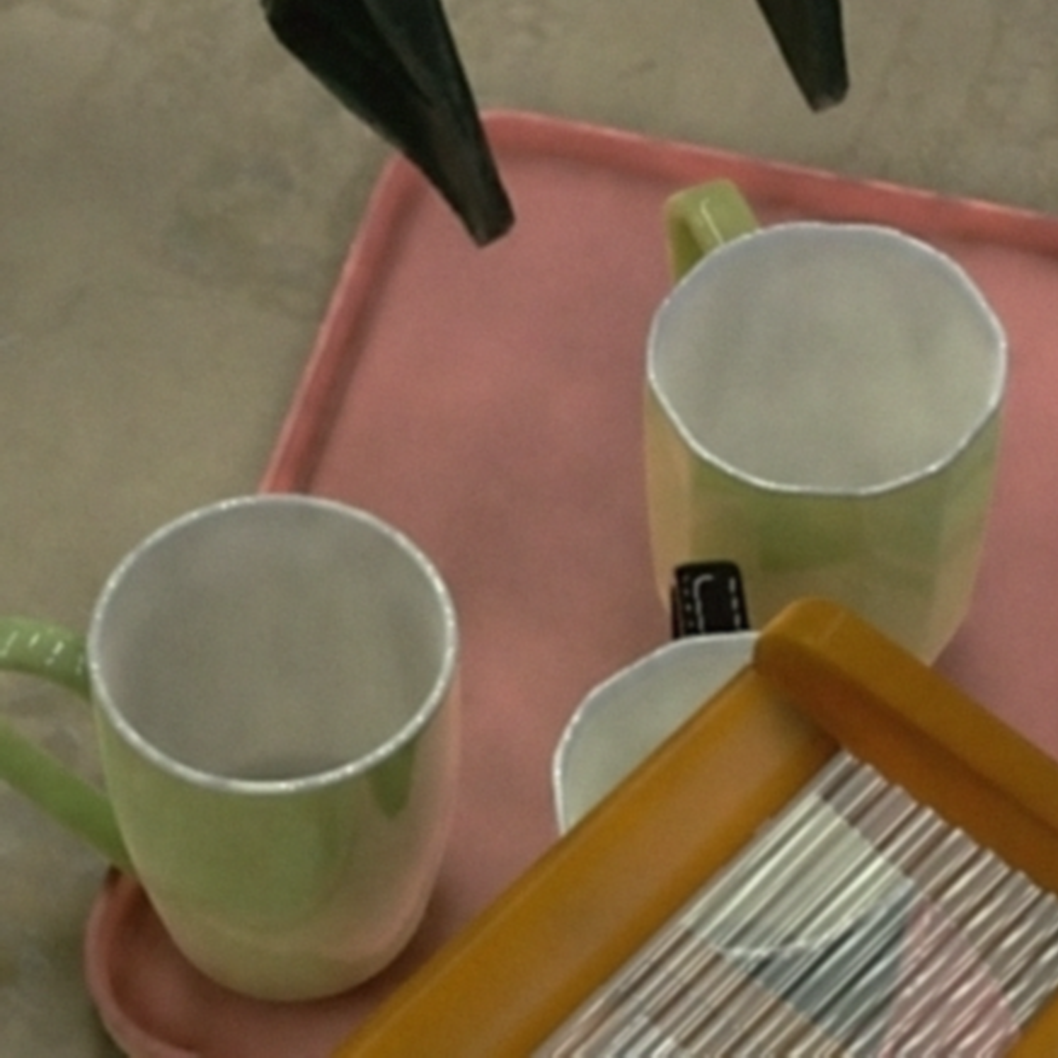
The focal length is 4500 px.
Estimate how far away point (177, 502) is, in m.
1.157
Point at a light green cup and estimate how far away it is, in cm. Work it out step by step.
Pixel: (277, 821)
Opposite edges: (230, 499), (230, 987)
Size in the image = 987 - 499 = 488 px
Real size ≈ 11.6 cm
Depth = focal length · real size / size in the image = 4500 · 11.6 / 488 = 107.0 cm
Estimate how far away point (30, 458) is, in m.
1.165
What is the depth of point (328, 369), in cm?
117.4
